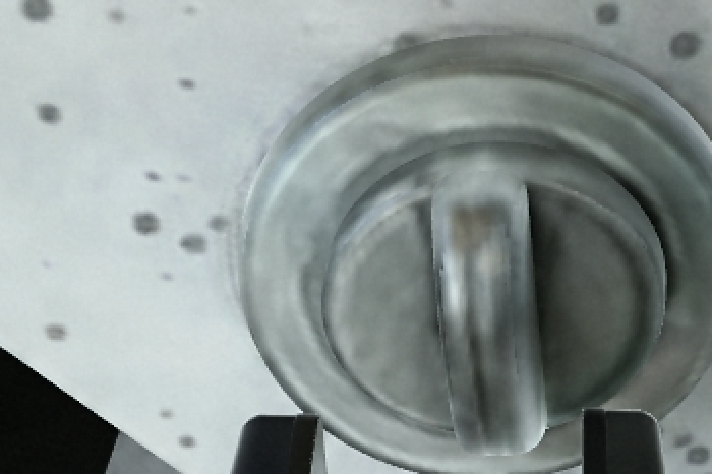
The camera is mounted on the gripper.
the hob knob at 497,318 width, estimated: 35 millimeters
